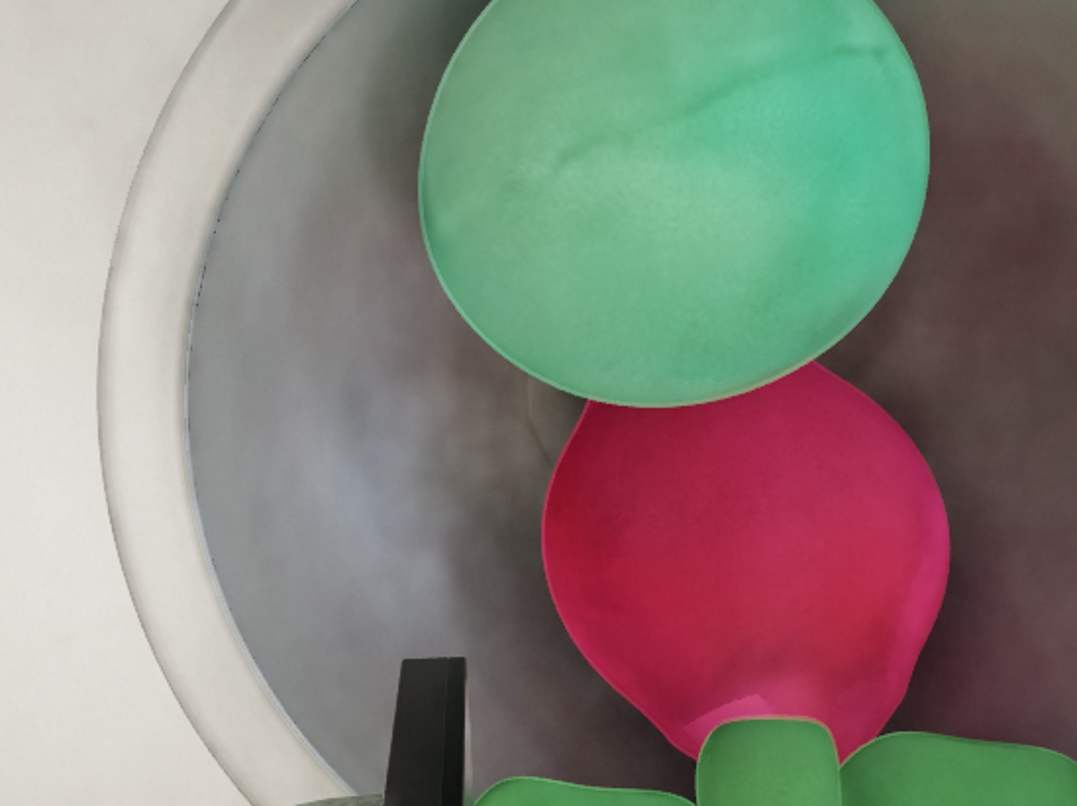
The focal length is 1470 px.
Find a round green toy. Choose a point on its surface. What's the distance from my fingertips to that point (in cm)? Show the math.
Where the fingertips would meet: pixel (774, 698), depth ≈ 17.0 cm
Round green toy: pixel (675, 108), depth ≈ 17.2 cm
Ahead = object depth - fingertip depth = 17.2 - 17.0 = 0.2 cm
Right of the fingertips ≈ -1.1 cm
Down from the fingertips ≈ -6.8 cm
Distance = sqrt(ahead^2 + right^2 + down^2) = sqrt(0.2^2 + (-1.1)^2 + (-6.8)^2) = 6.9 cm
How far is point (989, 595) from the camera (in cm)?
23.6
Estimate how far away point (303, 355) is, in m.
0.224
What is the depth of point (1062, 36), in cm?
20.3
